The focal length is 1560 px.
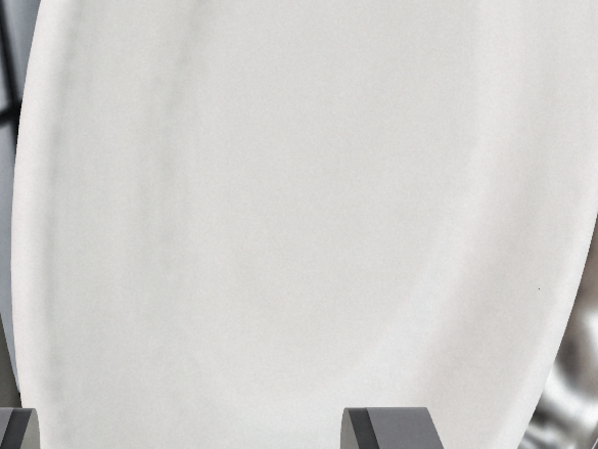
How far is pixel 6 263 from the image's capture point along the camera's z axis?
19.9cm

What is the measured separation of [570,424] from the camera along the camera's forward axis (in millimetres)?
359

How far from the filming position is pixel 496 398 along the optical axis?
0.31 meters

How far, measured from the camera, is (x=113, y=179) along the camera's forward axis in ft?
0.65

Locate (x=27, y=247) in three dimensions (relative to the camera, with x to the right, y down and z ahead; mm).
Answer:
(-31, 3, 179)

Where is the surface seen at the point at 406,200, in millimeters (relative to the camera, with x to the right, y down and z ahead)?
(19, -4, 284)

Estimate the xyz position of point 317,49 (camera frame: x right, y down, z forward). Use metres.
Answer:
(0.003, -0.027, 0.249)

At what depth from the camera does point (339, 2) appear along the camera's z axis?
9.92 inches

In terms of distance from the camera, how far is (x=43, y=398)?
186 millimetres

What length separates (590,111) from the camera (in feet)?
1.06

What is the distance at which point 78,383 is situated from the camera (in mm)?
196

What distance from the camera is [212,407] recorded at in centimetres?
23.8
